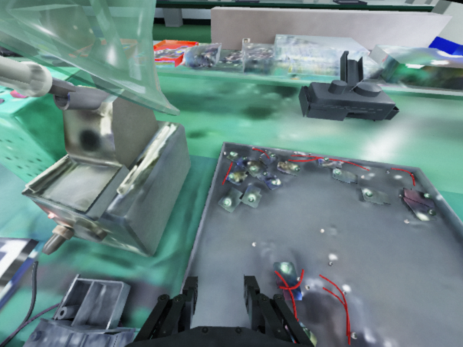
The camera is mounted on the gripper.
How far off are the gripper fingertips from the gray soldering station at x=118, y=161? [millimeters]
about 140 mm
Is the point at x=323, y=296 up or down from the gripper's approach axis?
down
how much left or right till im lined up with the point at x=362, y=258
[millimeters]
right 162 mm
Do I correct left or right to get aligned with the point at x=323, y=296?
right
